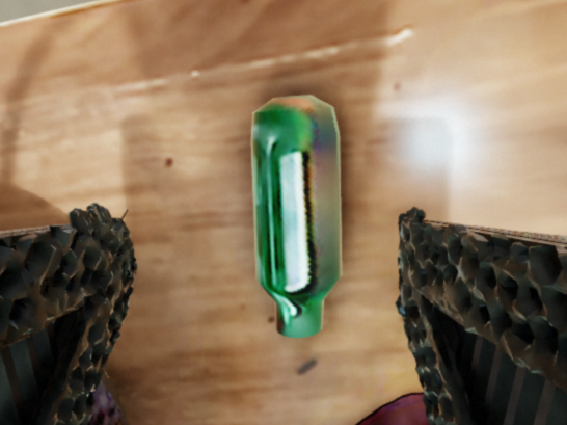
Operator: between the spot at pixel (x=16, y=221) and the spot at pixel (x=176, y=84) which is further from camera
Robot: The spot at pixel (x=16, y=221)
Operator: Does the gap between the lens and the small green cylinder seen at (x=303, y=235) exceed 7.4 centimeters? (Y/N)
Robot: Y
Operator: Of the two, the spot at pixel (x=91, y=281) and the spot at pixel (x=475, y=161), which is closest to the camera?
Robot: The spot at pixel (x=91, y=281)
Operator: How far back from the lens is the spot at pixel (x=224, y=188)?
Robot: Roughly 15 centimeters
Operator: Next, the distance between the spot at pixel (x=475, y=161) and the small green cylinder seen at (x=303, y=235).
Robot: Roughly 6 centimeters
Operator: camera to the spot at pixel (x=174, y=80) distance pls
Robot: Roughly 15 centimeters
Operator: Camera distance of the spot at pixel (x=564, y=40)?
Robot: Roughly 12 centimeters
